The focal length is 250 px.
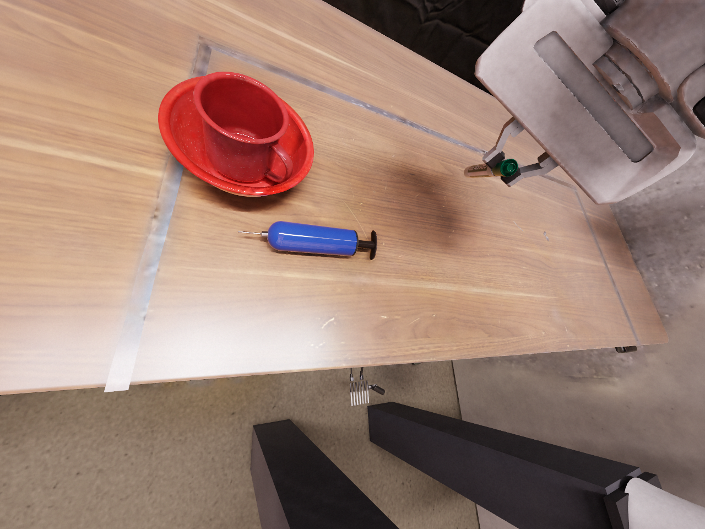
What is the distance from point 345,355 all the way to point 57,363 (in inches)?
10.12

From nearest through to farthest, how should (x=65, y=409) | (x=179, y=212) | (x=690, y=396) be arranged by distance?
(x=179, y=212), (x=690, y=396), (x=65, y=409)

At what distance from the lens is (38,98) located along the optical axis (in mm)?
258

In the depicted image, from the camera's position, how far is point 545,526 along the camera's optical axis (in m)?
0.50

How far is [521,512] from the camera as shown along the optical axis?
54.3cm

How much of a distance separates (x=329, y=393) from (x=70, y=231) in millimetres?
1082

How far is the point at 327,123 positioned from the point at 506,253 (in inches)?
17.33

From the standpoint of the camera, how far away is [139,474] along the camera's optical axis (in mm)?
793

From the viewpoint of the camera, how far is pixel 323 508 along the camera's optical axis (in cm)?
42.1

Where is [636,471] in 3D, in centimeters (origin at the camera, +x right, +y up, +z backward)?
(54.8, -40.0, -48.0)

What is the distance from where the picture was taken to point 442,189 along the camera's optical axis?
1.643ft

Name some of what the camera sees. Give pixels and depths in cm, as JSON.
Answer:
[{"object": "blue air pump", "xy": [330, 236], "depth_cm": 31.2}, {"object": "red cup", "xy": [233, 141], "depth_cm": 25.6}]

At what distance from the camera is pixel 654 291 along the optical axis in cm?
77.8

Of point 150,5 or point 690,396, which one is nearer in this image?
point 150,5

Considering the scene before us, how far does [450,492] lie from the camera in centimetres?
120.2

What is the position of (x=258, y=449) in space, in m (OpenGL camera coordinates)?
(-0.292, -0.572, -0.770)

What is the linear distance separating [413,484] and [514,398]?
60.6 cm

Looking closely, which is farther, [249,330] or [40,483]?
[40,483]
